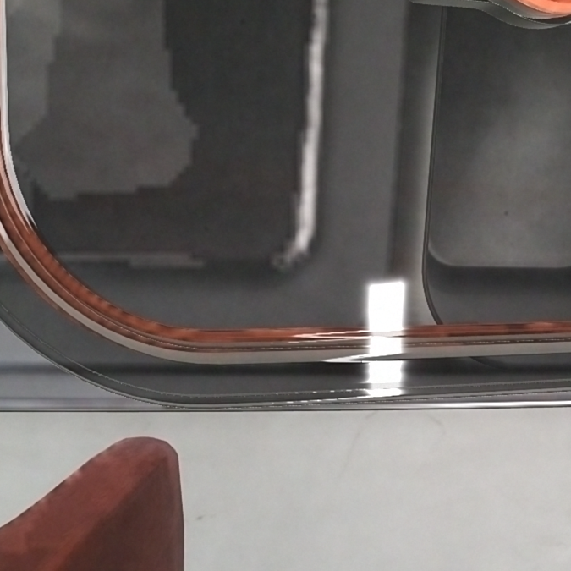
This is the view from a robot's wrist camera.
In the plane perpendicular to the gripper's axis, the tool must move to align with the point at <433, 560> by 0.7 cm left and 9.1 cm down.
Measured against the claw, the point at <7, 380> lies left.
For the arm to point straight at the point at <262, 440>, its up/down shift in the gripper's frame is 5.2 cm down.
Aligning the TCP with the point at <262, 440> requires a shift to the left.
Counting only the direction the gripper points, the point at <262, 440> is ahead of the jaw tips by 11.0 cm.
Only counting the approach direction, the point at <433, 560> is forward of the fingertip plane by 11.7 cm.
